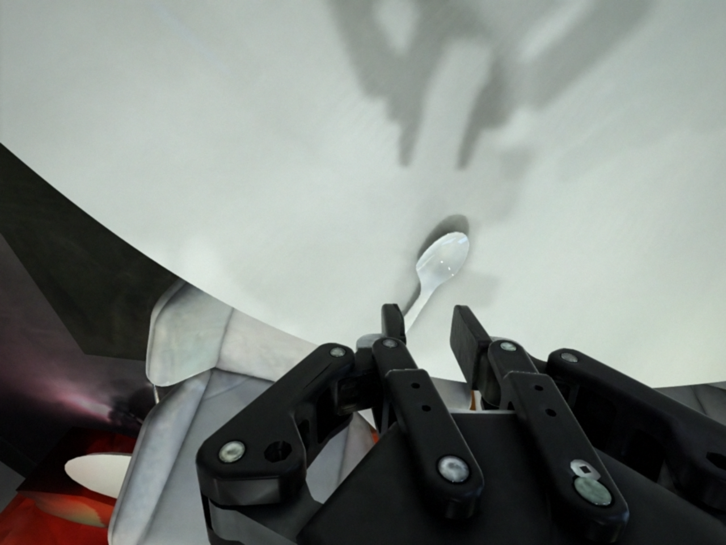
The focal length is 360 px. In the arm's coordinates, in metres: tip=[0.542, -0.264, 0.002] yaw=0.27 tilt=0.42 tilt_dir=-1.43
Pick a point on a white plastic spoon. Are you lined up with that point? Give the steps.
White plastic spoon: at (437, 259)
Spot straight below the gripper: (413, 216)
Gap right in the image ~ 0.022 m
Gap up in the image ~ -0.034 m
Image right, in the arm's axes = (cos(yaw), sin(yaw)) = (cos(0.27), sin(0.27)) = (0.964, 0.267)
Image up, in the arm's axes = (-sin(yaw), cos(yaw)) = (-0.267, 0.964)
Move = gap right * image right + gap up * image up = 0.022 * (0.964, 0.267) + (-0.034) * (-0.267, 0.964) = (0.030, -0.027) m
Target = tip + move = (0.542, -0.264) + (0.030, -0.027) = (0.572, -0.291) m
Distance to move = sqrt(0.030**2 + (-0.027)**2) = 0.040 m
Lined up (within 0.02 m)? 0.040 >= 0.02, so no
